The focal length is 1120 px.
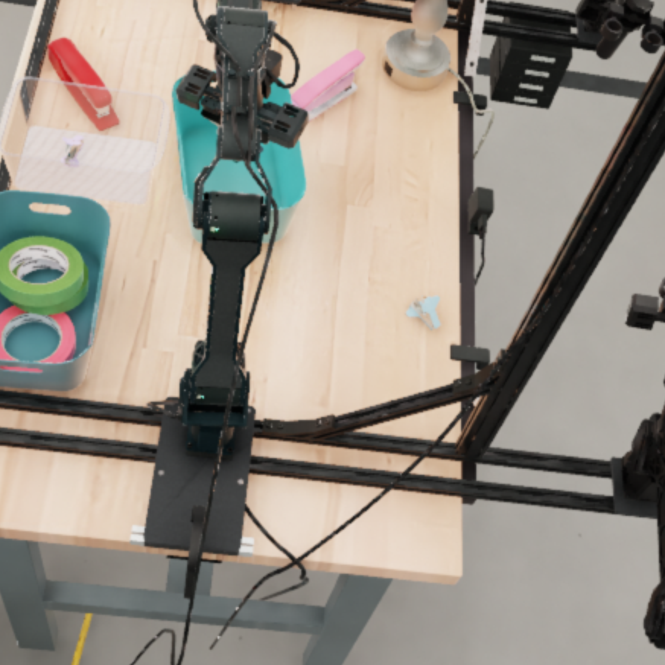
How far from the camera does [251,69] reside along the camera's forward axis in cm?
132.2

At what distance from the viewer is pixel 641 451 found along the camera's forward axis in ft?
4.962

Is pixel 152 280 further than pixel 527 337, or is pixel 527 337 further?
pixel 152 280

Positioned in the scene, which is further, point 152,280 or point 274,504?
point 152,280

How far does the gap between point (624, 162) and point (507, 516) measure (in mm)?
1593

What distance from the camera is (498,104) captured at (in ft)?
10.329

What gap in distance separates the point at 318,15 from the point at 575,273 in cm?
102.8

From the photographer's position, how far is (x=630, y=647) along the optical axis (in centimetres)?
241.0

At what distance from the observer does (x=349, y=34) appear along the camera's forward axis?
202.3 centimetres

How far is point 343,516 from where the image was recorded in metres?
1.557

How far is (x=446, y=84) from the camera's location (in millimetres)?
1995

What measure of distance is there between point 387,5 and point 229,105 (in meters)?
0.874

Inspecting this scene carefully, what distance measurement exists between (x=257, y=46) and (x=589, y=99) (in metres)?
2.073

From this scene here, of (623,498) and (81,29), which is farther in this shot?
(81,29)

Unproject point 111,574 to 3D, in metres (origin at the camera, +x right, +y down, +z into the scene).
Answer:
(-0.454, 0.497, 2.332)

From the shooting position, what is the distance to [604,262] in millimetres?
2919

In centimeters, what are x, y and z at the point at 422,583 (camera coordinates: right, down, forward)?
(19.2, 53.7, 241.5)
